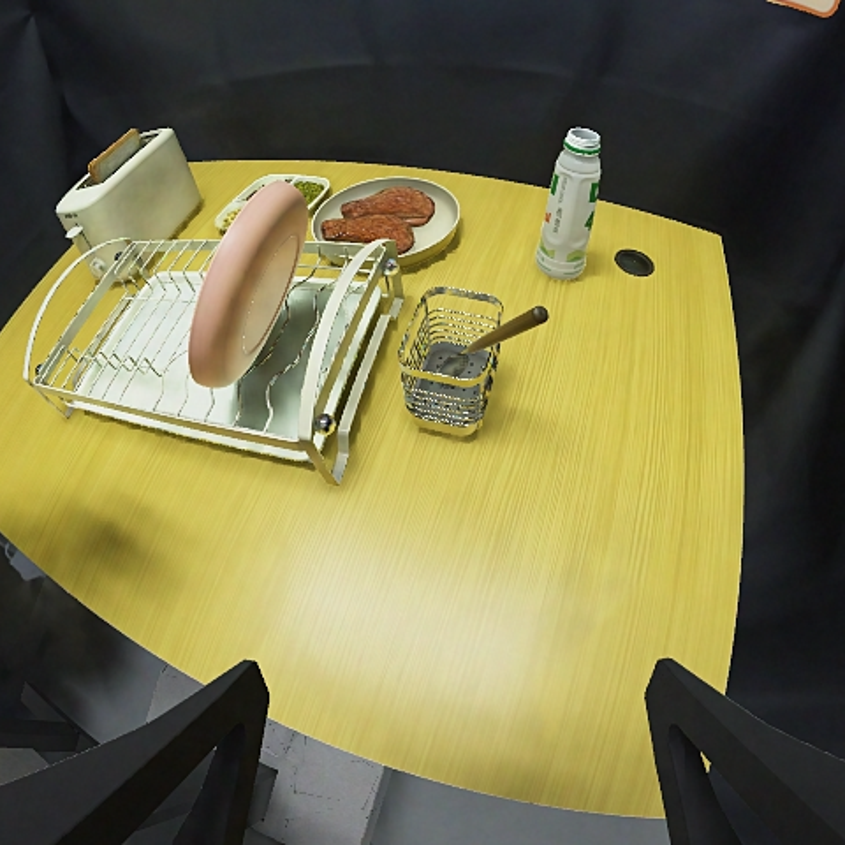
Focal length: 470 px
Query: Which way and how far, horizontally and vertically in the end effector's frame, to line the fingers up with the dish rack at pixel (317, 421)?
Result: You'd move 119 millimetres left and 38 millimetres down.
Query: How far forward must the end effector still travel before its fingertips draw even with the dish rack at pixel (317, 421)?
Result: 288 millimetres.
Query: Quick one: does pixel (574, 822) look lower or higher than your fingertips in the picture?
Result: Pixel (574, 822) is lower in the picture.
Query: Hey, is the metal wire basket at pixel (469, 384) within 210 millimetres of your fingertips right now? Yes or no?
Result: No
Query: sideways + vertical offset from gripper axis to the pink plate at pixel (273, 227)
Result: That's 147 millimetres left and 122 millimetres up.
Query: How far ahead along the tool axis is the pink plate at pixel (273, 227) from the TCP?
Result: 292 millimetres from the fingertips.
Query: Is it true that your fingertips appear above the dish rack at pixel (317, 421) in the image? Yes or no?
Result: No.
